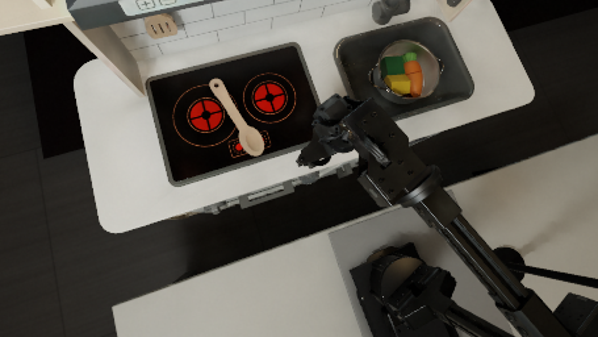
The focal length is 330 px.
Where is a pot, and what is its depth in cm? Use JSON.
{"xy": [397, 49], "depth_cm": 65.9}
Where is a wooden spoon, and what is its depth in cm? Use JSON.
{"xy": [256, 144], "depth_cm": 54.3}
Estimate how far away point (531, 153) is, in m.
1.205
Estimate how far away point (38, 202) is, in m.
1.006
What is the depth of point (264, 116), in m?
0.561
